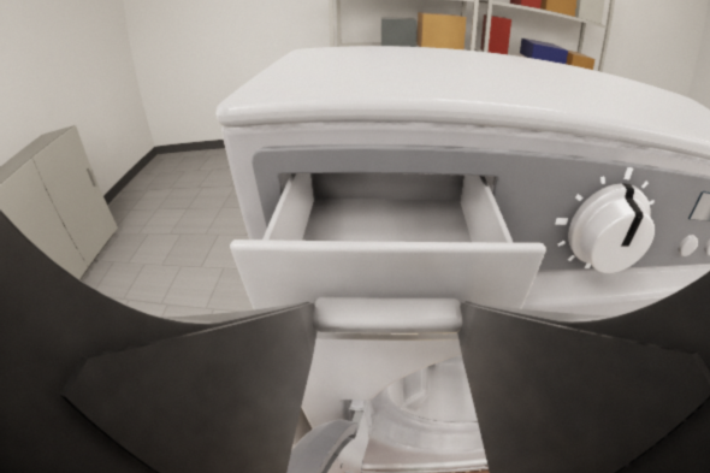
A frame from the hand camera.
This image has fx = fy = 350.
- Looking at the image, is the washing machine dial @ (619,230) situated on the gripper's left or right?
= right
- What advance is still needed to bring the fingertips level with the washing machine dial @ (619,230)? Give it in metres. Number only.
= 0.032
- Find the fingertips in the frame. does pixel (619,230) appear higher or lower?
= higher
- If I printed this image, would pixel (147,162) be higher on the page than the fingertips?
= yes
